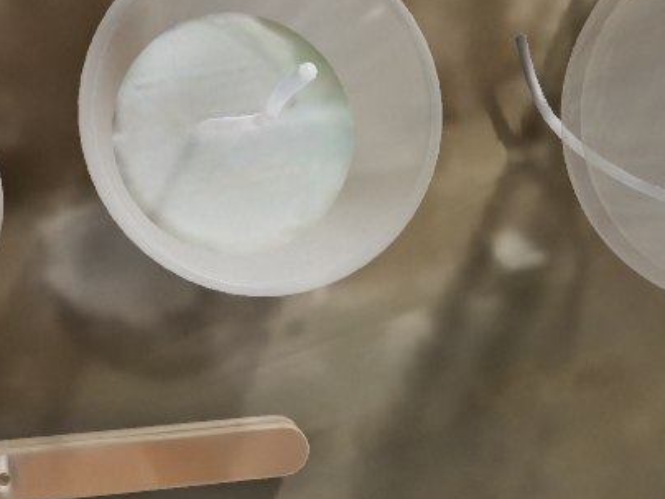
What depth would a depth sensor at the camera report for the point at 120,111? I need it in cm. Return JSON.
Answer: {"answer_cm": 23.1}
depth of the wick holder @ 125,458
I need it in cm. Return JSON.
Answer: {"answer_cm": 23.9}
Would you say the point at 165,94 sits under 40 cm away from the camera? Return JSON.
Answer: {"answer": true}
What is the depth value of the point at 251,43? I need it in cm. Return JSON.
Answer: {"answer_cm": 23.5}
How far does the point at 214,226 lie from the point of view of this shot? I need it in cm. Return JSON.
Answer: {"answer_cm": 23.5}
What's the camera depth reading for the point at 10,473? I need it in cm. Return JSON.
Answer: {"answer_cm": 23.5}
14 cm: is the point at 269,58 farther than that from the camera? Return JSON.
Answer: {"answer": true}
